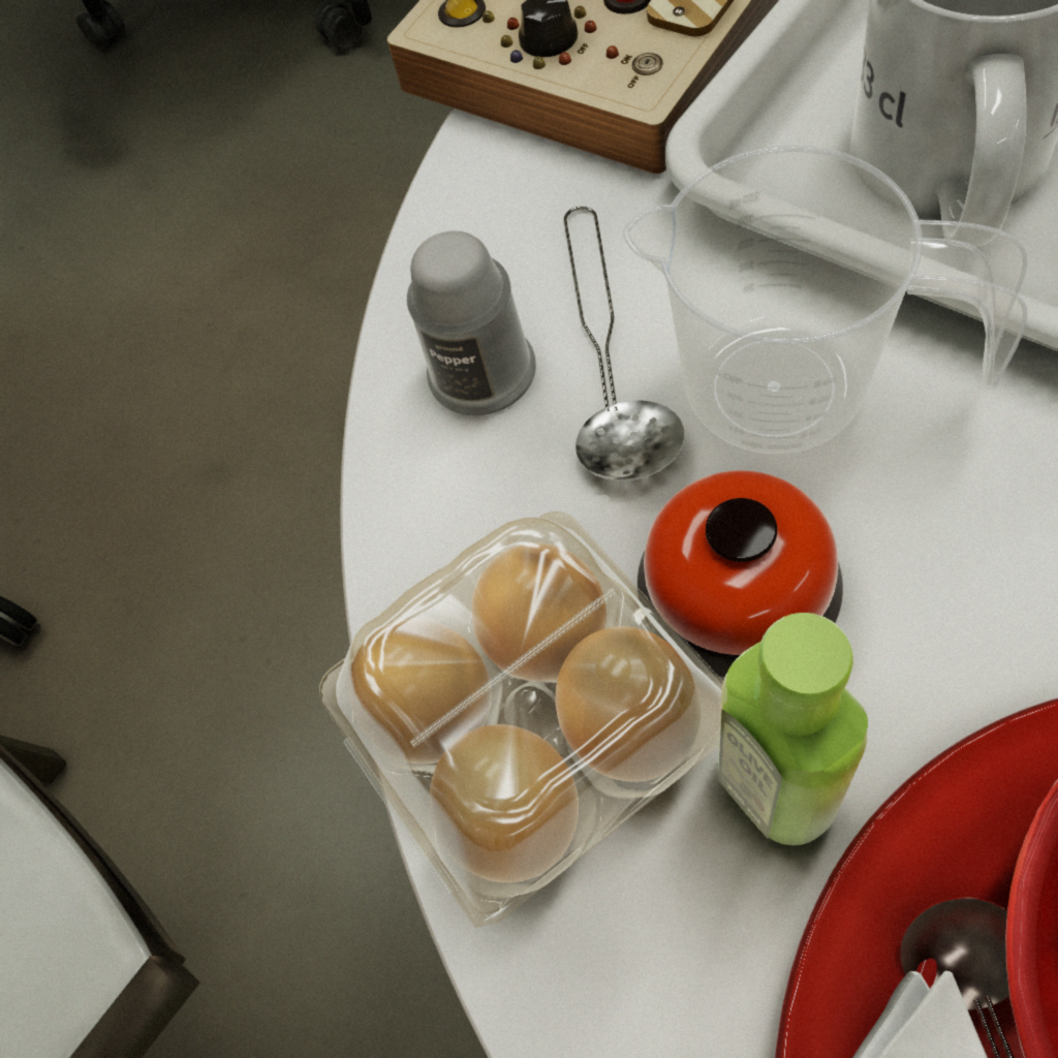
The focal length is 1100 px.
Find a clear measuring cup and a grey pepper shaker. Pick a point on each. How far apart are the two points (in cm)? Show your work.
Clear measuring cup: pixel (805, 225), depth ≈ 40.4 cm
Grey pepper shaker: pixel (447, 302), depth ≈ 39.6 cm
Difference in the image plane ≈ 13.4 cm
Depth difference = 40.4 - 39.6 = 0.8 cm
Total distance = √(difference in the image plane² + depth difference²) = √(13.4² + 0.8²) = 13.4 cm
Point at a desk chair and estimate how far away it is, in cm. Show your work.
Pixel: (347, 24)
Opposite edges: (343, 4), (343, 50)
Size in the image = 50 - 4 = 46 px
Physical size ≈ 6.9 cm
Depth = focal length · physical size / size in the image = 1100 · 6.9 / 46 = 165.0 cm
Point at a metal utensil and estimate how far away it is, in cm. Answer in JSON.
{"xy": [620, 448], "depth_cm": 42.8}
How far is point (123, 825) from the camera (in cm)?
116.3
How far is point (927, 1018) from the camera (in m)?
0.287
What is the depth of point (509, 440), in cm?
44.0
